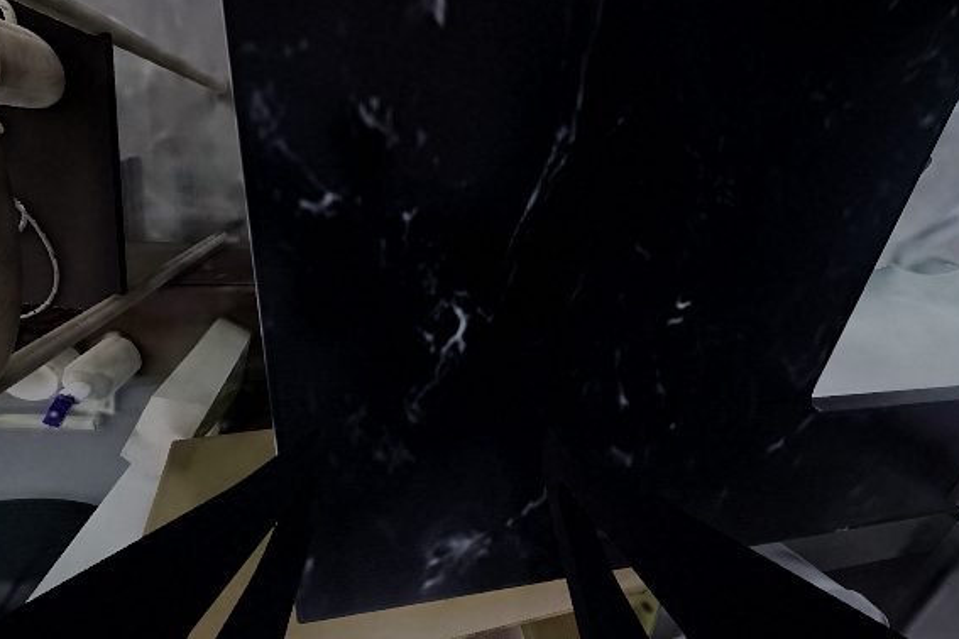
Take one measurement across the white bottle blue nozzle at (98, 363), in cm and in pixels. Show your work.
Physical size ≈ 7.3 cm
Opposite edges: (87, 351), (118, 386)
Size in the image = sqrt((118 - 87)^2 + (386 - 351)^2) = 47 px
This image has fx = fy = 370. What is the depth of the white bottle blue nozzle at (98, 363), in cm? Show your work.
Distance = focal length * physical size / size in the image = 370 * 7.3 / 47 = 57.5 cm
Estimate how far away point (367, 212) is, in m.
0.131
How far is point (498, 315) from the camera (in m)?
0.156
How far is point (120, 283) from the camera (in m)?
0.527
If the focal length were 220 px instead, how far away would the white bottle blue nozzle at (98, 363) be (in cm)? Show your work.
Distance = focal length * physical size / size in the image = 220 * 7.3 / 47 = 34.2 cm
